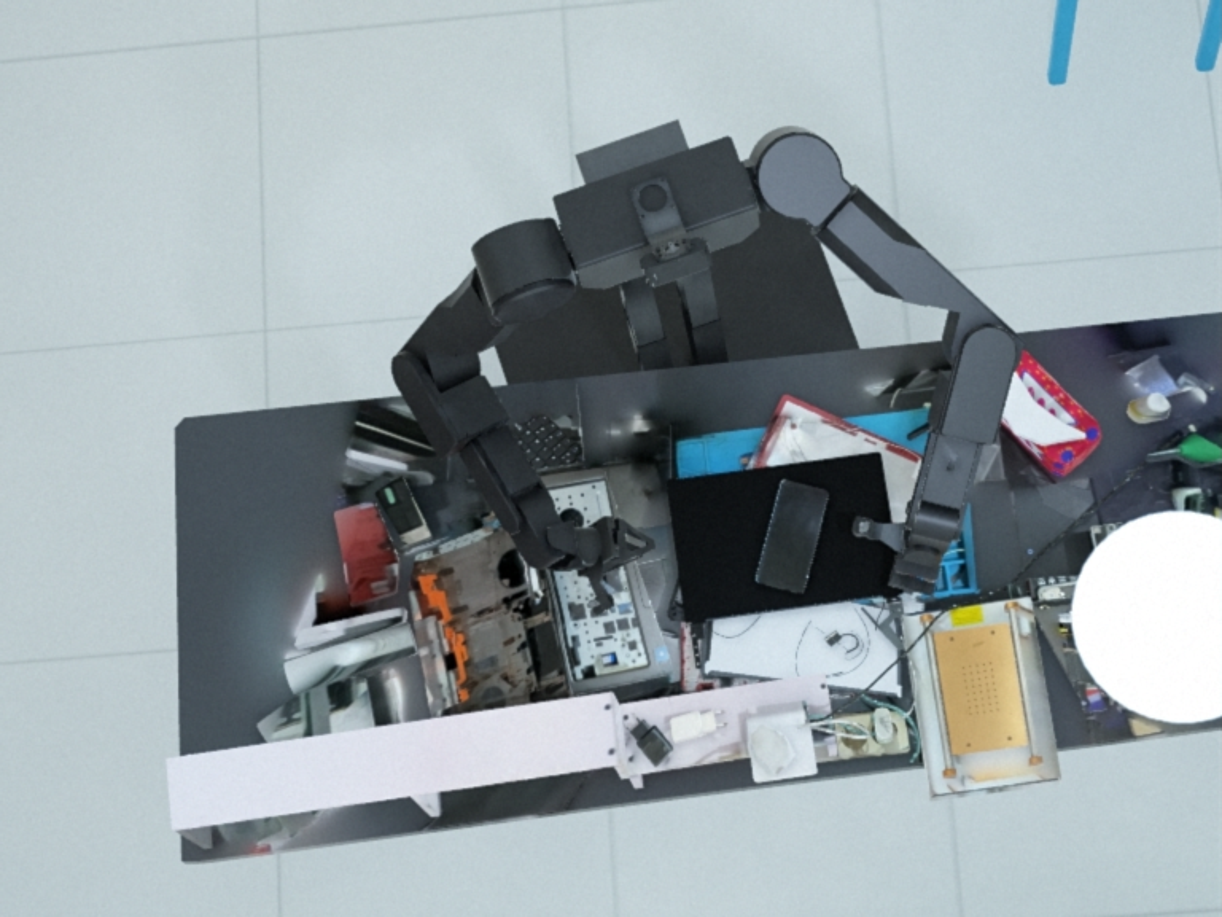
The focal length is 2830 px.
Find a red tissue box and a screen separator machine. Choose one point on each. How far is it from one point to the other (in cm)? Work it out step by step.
Red tissue box: at (1073, 440), depth ≈ 429.2 cm
Screen separator machine: at (960, 674), depth ≈ 418.3 cm
Offset across the image ≈ 39.3 cm
Depth offset = 429.2 - 418.3 = 10.9 cm
Straight-line distance = √(offset across the image² + depth offset²) = √(39.3² + 10.9²) = 40.8 cm
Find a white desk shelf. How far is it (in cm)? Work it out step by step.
Position in the image: (293, 771)
Edge pixels: (170, 803), (830, 711)
Size in the image = √((830 - 170)² + (803 - 711)²) = 666 px
Actual size ≈ 98.2 cm
Distance = focal length · actual size / size in the image = 2830 · 98.2 / 666 = 417.3 cm
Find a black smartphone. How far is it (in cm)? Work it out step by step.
Position in the image: (804, 529)
Edge pixels: (779, 588), (805, 484)
Size in the image = √((805 - 779)² + (588 - 484)²) = 107 px
Actual size ≈ 17.0 cm
Distance = focal length · actual size / size in the image = 2830 · 17.0 / 107 = 449.6 cm
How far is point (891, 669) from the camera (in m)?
4.291
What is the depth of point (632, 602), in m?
4.347
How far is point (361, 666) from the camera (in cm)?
432.7
